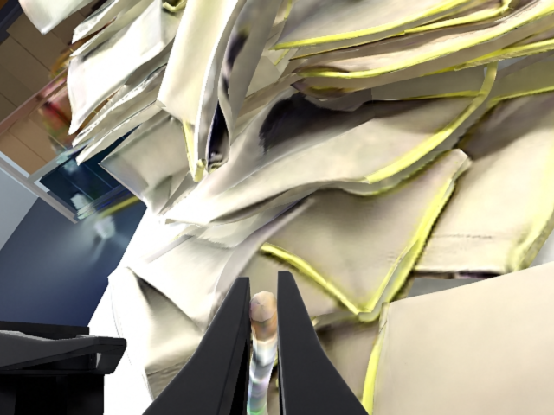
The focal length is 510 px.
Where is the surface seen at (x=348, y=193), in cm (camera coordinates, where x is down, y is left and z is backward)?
(-1.2, -6.2, -43.5)

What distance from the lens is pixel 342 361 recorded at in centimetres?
41.2

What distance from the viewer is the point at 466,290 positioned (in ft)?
1.238

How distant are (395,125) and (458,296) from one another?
0.538ft

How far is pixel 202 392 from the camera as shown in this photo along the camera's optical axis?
84mm

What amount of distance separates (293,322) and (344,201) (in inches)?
13.37

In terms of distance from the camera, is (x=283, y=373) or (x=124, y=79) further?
(x=124, y=79)

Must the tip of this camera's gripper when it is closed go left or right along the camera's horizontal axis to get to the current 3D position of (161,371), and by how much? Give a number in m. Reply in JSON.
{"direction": "left", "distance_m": 0.082}

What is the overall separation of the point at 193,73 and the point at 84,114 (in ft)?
0.949

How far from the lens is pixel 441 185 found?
43.4cm

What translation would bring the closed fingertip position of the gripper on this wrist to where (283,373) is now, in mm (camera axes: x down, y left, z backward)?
(7, -4, 44)

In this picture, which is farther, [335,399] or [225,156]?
[225,156]

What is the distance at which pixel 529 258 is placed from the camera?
14.73 inches

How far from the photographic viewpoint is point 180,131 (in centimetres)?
71.1

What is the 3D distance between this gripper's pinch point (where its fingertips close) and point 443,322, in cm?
27.5

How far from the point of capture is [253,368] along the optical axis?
0.164 metres

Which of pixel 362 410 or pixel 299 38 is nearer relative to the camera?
pixel 362 410

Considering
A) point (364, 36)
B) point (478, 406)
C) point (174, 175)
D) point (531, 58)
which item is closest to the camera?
point (478, 406)

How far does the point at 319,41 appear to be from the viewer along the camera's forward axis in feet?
1.473

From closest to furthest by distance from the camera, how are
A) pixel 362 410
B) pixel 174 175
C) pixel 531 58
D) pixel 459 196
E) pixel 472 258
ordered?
pixel 362 410 → pixel 472 258 → pixel 459 196 → pixel 531 58 → pixel 174 175

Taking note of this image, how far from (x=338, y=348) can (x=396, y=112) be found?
224 mm

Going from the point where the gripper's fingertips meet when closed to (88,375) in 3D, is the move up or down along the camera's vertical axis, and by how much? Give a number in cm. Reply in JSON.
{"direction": "down", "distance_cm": 7.1}

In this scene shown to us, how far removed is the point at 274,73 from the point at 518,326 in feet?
1.718

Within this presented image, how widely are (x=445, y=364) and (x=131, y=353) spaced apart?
36.8 cm

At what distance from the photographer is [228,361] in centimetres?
9.2

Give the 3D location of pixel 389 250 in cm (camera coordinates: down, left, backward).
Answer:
(3.6, -9.5, -42.3)

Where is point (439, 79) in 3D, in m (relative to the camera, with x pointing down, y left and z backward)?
(-0.129, -0.164, -0.507)
